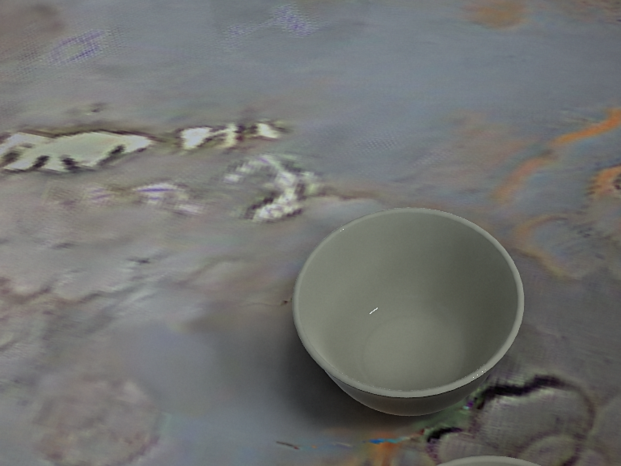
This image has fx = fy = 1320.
**Question:** If I'm looking through this camera, how far away is the tea cup located at (428, 345), in cm? Format: JSON
**Answer:** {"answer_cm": 38.0}

**Question:** If I'm looking through this camera, how far away is the spot at (551, 434), in cm? Format: JSON
**Answer:** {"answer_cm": 36.4}

**Question:** If I'm looking through this camera, how far away is the spot at (615, 312), in cm? Format: JSON
**Answer:** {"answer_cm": 38.7}

**Question:** If I'm looking through this camera, how far away is the spot at (559, 294), in cm? Format: JSON
**Answer:** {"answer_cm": 39.2}

**Question:** If I'm looking through this camera, how far away is the spot at (606, 439), in cm? Format: JSON
**Answer:** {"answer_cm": 36.1}

